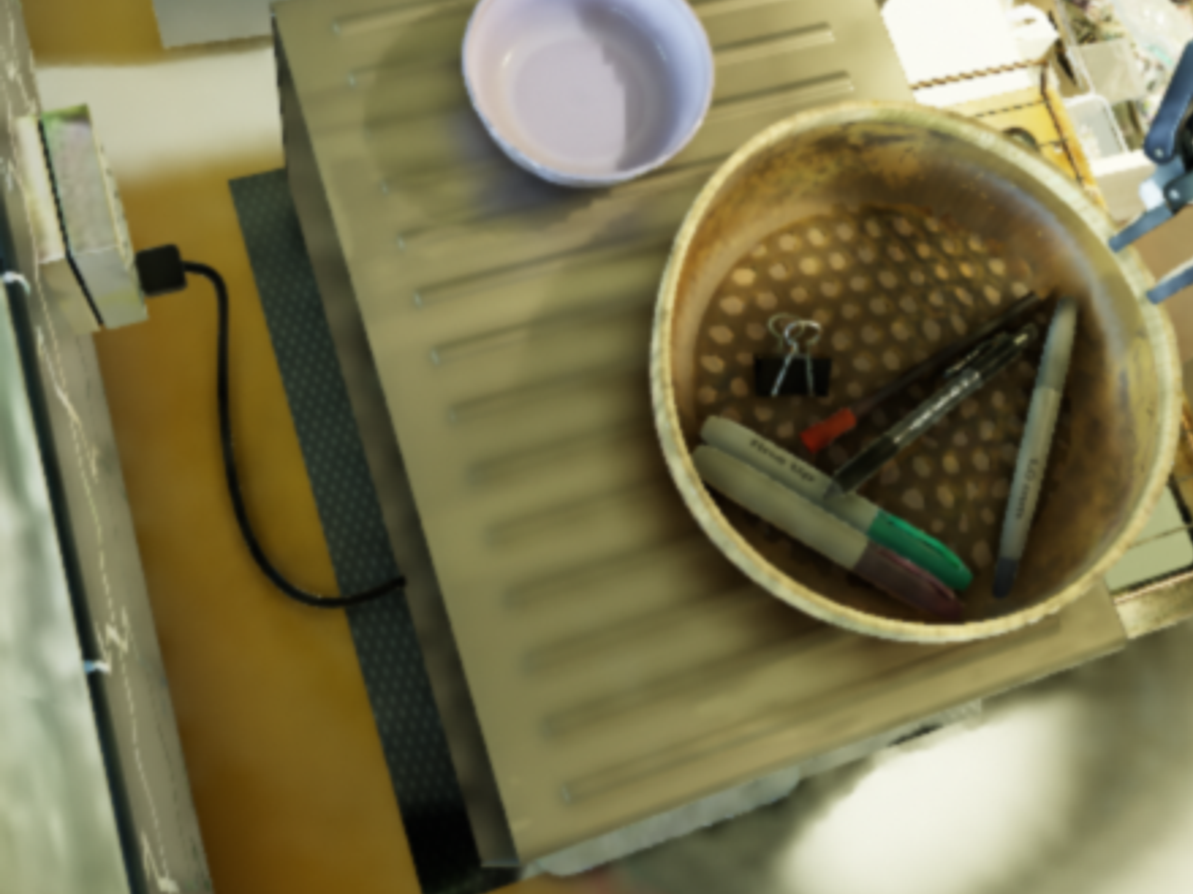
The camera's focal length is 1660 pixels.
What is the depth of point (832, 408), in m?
0.777
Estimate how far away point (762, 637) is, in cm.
74.2
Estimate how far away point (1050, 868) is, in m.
0.989
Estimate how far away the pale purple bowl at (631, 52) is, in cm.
79.2
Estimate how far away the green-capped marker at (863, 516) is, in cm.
74.6
